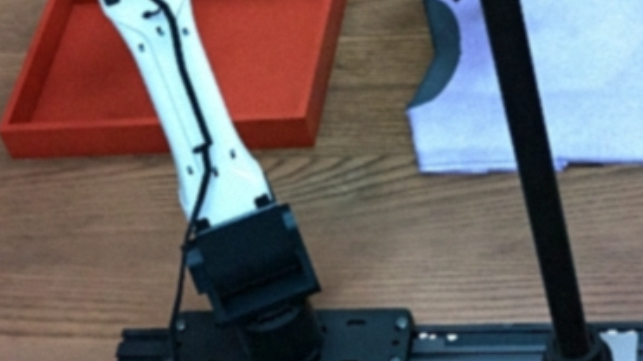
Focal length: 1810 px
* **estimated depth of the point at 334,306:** 4.9 ft
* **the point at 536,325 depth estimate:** 4.6 ft
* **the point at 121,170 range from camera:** 5.5 ft
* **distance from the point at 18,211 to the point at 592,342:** 1.9 ft
